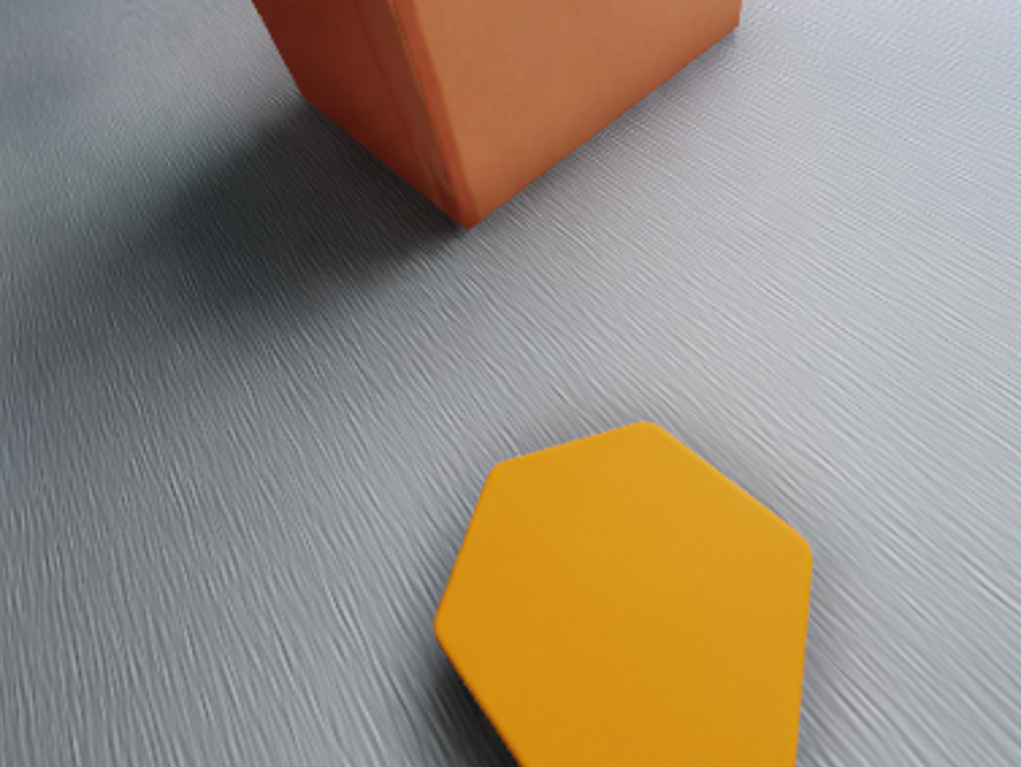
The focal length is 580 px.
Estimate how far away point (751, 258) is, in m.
0.12
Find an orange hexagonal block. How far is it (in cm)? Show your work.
Location: (672, 692)
Edges: (444, 654), (809, 591)
Apparent size = √((809 - 444)² + (654 - 591)²) = 370 px
Real size ≈ 4.8 cm
Depth = focal length · real size / apparent size = 580 · 4.8 / 370 = 7.5 cm
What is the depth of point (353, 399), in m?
0.12
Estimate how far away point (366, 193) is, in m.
0.16
